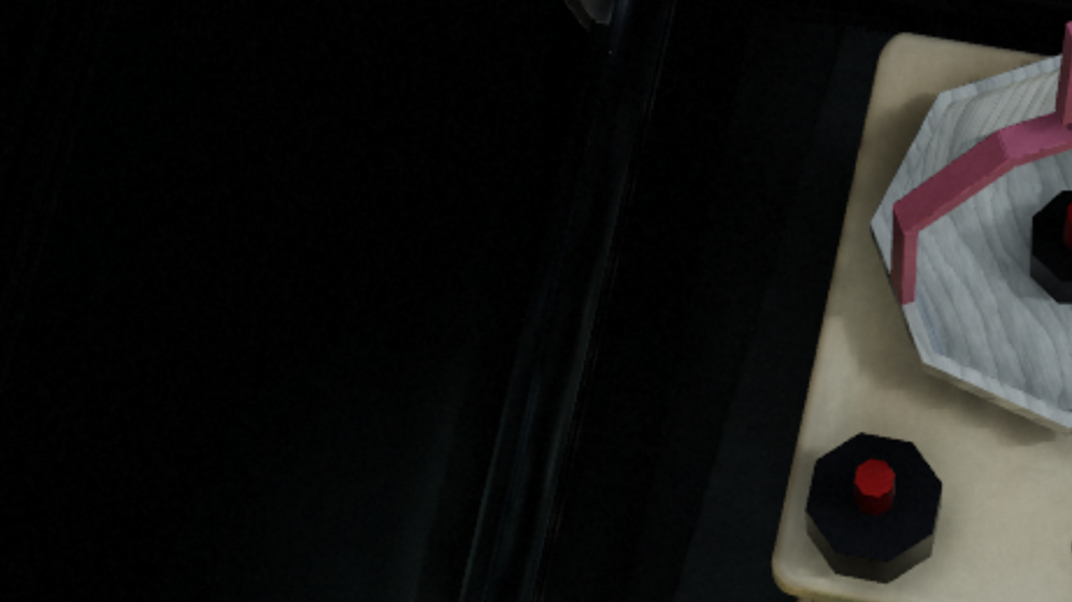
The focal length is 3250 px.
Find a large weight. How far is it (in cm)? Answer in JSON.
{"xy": [870, 482], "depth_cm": 75.0}
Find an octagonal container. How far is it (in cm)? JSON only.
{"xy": [973, 314], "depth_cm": 79.2}
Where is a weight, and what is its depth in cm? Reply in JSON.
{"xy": [1061, 235], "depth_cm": 78.1}
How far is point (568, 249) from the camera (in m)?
0.916
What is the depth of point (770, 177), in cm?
93.3
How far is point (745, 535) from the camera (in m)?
0.897
